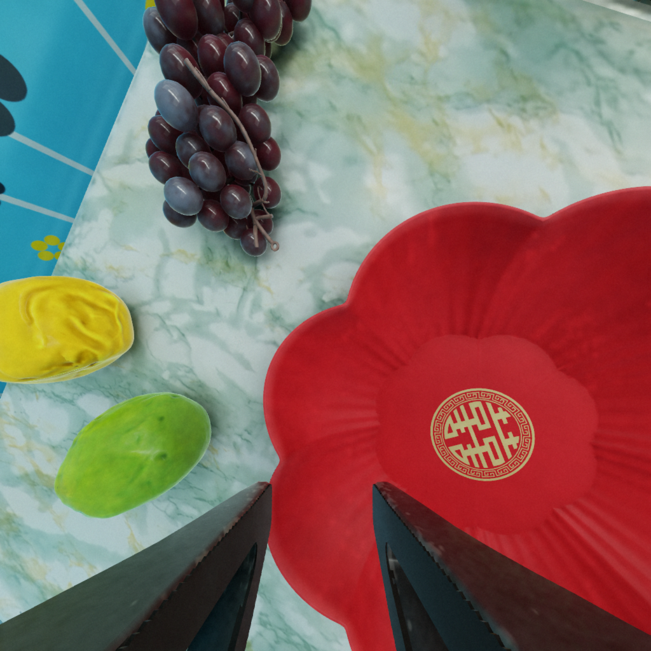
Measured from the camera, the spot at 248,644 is 6.8 inches away.
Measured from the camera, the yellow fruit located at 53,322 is 5.0 inches away.
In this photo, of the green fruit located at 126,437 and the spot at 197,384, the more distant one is the spot at 197,384.
